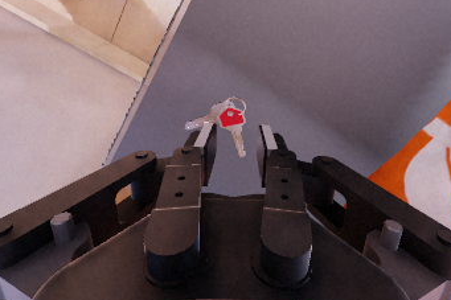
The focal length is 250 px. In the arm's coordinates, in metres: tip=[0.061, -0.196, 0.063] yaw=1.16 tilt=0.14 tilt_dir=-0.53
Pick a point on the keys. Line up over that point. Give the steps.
Keys: at (220, 112)
Going straight down, the gripper lands at: (240, 100)
Gap right in the image: about -0.016 m
Gap up in the image: about -0.010 m
Image right, in the arm's axes = (cos(yaw), sin(yaw)) = (cos(1.16), sin(1.16)) = (0.399, 0.917)
Image up, in the arm's axes = (-sin(yaw), cos(yaw)) = (-0.917, 0.399)
Move = gap right * image right + gap up * image up = -0.016 * (0.399, 0.917) + (-0.010) * (-0.917, 0.399) = (0.003, -0.019) m
Goal = tip + move = (0.061, -0.196) + (0.003, -0.019) = (0.064, -0.215) m
Distance to move = sqrt(0.003^2 + (-0.019)^2) = 0.019 m
Lined up before the move (within 0.02 m)? 0.019 < 0.02, so yes
